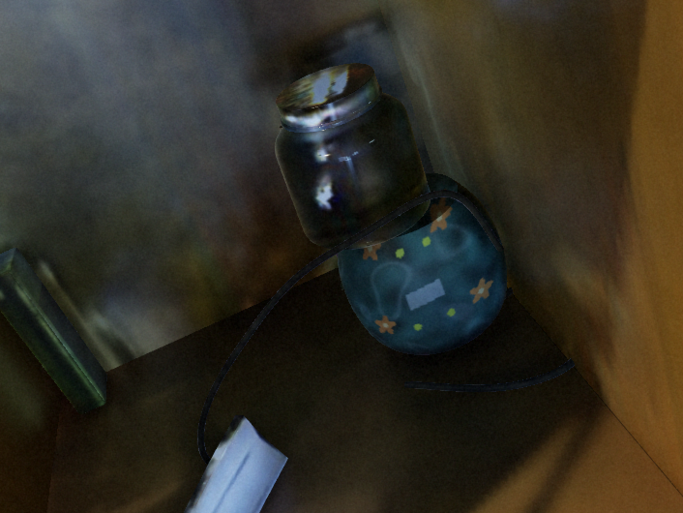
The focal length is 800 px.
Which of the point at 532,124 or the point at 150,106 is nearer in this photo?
the point at 532,124

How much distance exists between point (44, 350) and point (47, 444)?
6.7 centimetres

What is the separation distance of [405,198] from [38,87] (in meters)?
0.256

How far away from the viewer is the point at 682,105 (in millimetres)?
218

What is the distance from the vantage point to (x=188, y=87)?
0.540 meters

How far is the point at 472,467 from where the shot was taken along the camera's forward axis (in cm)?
41.4

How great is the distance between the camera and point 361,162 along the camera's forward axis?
0.421m

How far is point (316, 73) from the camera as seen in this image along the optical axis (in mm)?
464

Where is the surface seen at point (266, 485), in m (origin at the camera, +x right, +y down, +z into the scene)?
(-0.043, 0.131, 0.449)

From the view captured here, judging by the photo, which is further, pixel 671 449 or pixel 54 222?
pixel 54 222

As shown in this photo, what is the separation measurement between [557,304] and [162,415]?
0.283m

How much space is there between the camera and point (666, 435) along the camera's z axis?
345mm

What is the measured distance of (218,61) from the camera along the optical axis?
1.761ft

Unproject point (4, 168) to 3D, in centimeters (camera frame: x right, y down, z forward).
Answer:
(-22.6, -5.9, 53.6)

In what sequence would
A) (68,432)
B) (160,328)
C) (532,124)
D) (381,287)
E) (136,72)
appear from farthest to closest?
(160,328)
(68,432)
(136,72)
(381,287)
(532,124)

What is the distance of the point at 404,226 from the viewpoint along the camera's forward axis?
443 mm

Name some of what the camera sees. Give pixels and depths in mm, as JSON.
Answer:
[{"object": "cord", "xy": [284, 290], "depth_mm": 431}, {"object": "green elongated box", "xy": [27, 313], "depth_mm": 536}]

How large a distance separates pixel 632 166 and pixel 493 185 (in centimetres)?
18.6
